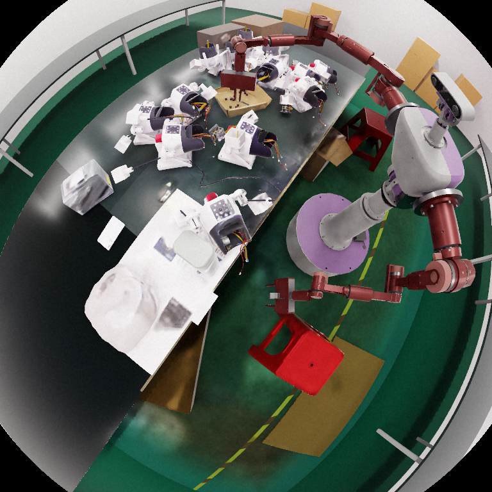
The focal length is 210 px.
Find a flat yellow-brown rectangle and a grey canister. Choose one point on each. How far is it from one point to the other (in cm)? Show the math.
Flat yellow-brown rectangle: at (353, 354), depth ≈ 138.6 cm
Grey canister: at (196, 255), depth ≈ 48.9 cm
Difference in the image plane ≈ 131.6 cm
Depth difference = 138.6 − 48.9 = 89.7 cm
Total distance = √(difference in the image plane² + depth difference²) = √(131.6² + 89.7²) = 159.3 cm
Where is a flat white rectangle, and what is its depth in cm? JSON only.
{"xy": [107, 243], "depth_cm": 71.8}
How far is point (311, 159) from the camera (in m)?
1.462
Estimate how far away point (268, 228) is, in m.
1.584
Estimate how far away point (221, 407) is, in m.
1.246
